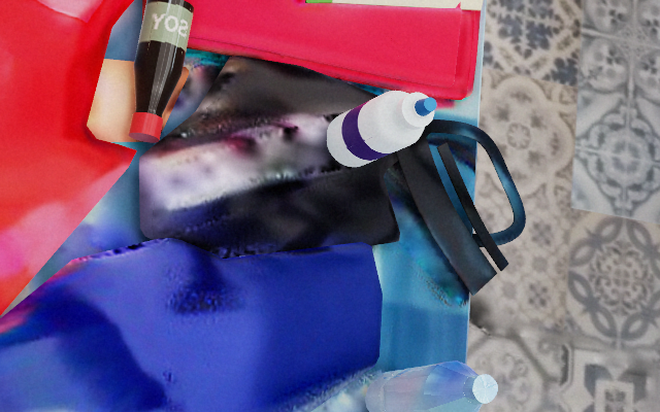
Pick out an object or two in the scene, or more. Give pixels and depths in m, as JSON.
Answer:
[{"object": "dark sauce bottle", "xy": [152, 100], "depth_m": 1.997}, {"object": "white bottle", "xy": [398, 131], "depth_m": 1.953}]

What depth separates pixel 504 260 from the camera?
7.085 feet

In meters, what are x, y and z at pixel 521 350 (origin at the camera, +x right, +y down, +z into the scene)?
(0.289, 0.219, 2.964)

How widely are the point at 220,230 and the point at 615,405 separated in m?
1.18

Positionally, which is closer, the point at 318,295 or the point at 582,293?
the point at 318,295

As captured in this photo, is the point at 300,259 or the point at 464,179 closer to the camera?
the point at 300,259

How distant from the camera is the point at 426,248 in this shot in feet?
6.98

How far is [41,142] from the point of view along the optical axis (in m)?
1.93

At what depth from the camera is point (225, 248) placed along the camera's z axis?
2.00 metres

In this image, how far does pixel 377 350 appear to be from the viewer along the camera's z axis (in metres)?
2.05

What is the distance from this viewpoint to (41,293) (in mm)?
1921

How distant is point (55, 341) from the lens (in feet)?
6.22

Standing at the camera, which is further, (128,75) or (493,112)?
(493,112)

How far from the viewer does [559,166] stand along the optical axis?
305.3 centimetres

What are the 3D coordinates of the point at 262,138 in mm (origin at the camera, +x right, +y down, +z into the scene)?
(-70, -70, 2031)

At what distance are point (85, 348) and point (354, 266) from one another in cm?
30.7

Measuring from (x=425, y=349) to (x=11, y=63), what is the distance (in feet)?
1.76

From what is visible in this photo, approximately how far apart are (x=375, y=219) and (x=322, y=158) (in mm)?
89
